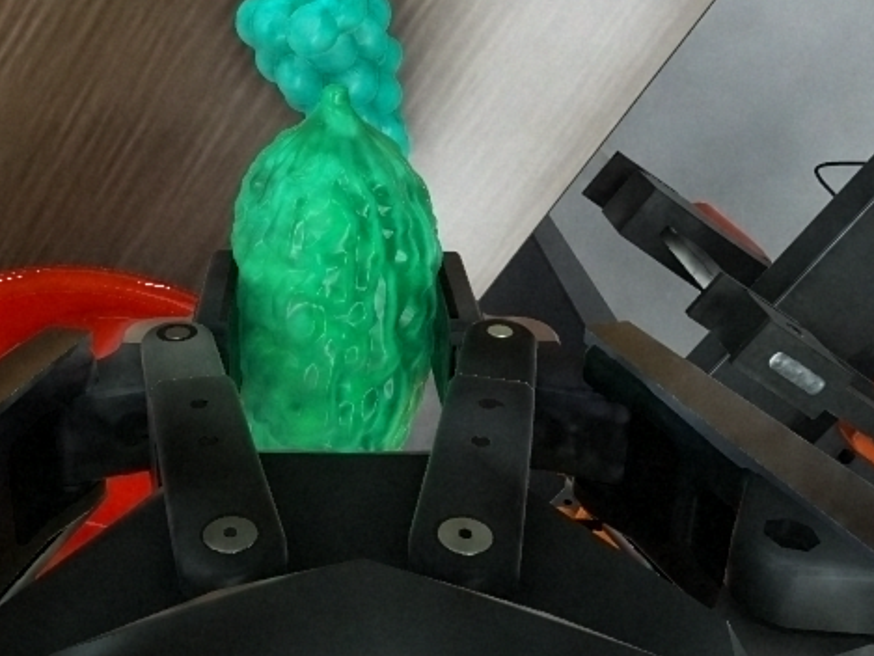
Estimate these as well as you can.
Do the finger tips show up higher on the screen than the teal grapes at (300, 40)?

no

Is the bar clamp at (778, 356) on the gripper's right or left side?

right

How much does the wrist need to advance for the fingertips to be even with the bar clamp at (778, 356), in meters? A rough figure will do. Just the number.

0.05

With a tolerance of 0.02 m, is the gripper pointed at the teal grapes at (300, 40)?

no

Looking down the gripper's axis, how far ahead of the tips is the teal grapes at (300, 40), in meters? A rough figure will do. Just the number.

0.05

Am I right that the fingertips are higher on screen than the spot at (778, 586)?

yes

